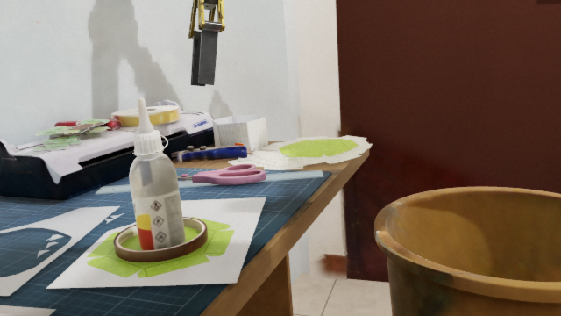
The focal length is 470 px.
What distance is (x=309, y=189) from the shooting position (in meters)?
0.600

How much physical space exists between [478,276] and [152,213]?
0.455 m

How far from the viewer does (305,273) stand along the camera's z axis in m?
1.940

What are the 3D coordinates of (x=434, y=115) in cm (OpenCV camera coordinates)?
(52.6, -14.5, 162.1)

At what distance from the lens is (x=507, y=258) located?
3.289 feet

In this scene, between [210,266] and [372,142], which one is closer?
[210,266]

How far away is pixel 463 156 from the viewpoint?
1625 mm

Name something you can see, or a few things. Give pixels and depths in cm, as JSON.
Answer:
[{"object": "pink scissors", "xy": [252, 175], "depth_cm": 63.8}, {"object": "green hexagon paper sheet", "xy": [232, 225], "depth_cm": 48.8}, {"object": "clear ruler", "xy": [296, 175], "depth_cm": 66.0}, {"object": "cut green hexagon", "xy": [308, 147], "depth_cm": 82.6}, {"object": "white paper offcut", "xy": [67, 225], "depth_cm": 52.5}, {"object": "blue utility knife", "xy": [188, 154], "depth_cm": 79.8}]

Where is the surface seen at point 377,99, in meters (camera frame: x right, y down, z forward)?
(0.340, -0.205, 1.666)

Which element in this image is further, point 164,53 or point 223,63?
point 223,63

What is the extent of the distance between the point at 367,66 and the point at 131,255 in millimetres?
1367

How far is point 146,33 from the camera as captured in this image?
0.995 meters

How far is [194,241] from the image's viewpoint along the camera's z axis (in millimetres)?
430

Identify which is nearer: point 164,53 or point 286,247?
point 286,247

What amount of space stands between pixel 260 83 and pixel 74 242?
1122 mm

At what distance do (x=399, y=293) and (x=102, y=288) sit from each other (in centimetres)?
54.7

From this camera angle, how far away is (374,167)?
5.667ft

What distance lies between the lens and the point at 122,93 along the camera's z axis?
3.049ft
